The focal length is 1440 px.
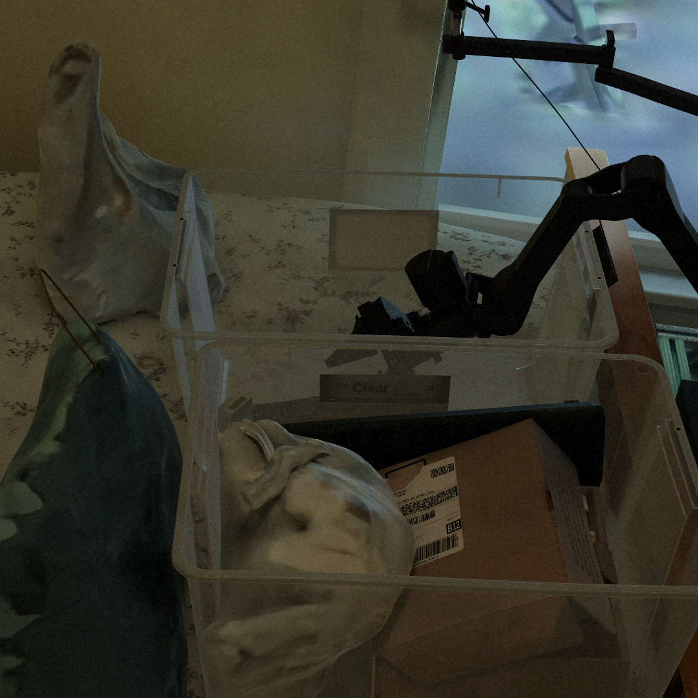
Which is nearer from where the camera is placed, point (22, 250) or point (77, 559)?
point (77, 559)

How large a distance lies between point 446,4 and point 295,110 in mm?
315

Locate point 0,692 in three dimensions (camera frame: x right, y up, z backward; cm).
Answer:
(-34.8, -34.3, -143.4)

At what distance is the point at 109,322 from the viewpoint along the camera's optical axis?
209.4 centimetres

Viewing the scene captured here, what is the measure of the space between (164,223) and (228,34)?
0.50 m

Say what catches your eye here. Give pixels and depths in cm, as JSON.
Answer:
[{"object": "teal bag", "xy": [95, 509], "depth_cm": 138.8}, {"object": "container", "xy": [462, 660], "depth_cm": 143.7}]

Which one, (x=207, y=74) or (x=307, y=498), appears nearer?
(x=307, y=498)

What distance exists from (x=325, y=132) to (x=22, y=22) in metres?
0.54

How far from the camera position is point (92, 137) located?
192.7cm

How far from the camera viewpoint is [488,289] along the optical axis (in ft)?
6.21

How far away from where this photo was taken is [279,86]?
8.019 ft

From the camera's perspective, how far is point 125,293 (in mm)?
2065

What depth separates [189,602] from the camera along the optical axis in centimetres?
166.1

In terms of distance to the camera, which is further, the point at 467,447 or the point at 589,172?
the point at 589,172

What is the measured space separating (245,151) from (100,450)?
120.9 cm

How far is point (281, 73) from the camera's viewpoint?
2430mm

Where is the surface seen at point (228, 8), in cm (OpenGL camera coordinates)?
(-19.9, 56.4, -237.1)

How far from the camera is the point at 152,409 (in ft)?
4.99
